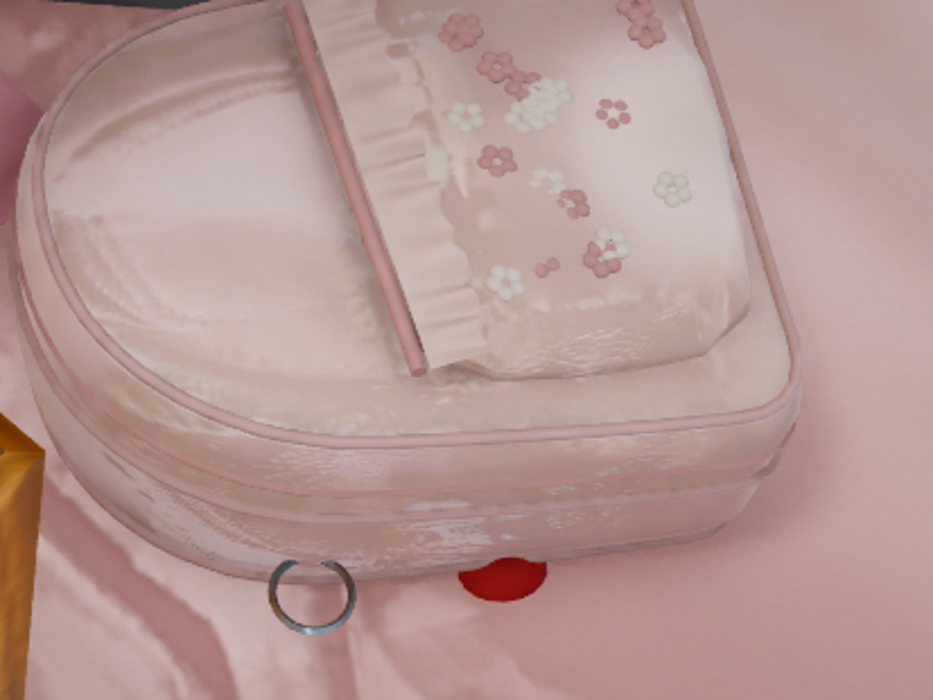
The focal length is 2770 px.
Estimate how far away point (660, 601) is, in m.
0.431
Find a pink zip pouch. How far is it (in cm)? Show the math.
Position in the image: (511, 184)
Edge pixels: (36, 405), (749, 173)
Size in the image = sqrt((749 - 36)^2 + (405 - 173)^2) = 750 px
Real size ≈ 11.1 cm
Distance from the camera = focal length * real size / size in the image = 2770 * 11.1 / 750 = 41.0 cm
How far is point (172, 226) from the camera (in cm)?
39.6
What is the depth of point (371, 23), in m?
0.409
